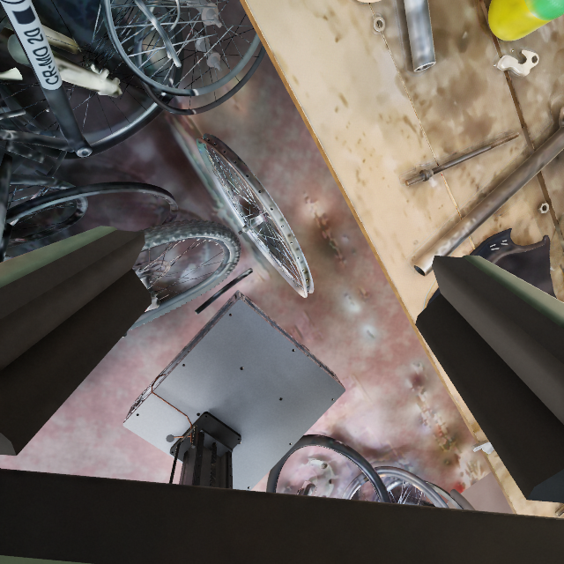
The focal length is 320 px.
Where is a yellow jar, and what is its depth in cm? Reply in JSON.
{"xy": [516, 27], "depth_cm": 40.9}
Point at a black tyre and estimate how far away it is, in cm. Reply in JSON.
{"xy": [383, 498], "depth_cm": 137.1}
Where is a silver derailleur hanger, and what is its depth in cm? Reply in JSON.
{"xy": [501, 65], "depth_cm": 44.8}
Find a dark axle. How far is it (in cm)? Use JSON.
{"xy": [426, 176], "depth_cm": 45.4}
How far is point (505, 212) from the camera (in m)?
0.503
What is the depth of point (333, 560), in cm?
2.0
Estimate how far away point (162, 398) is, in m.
1.058
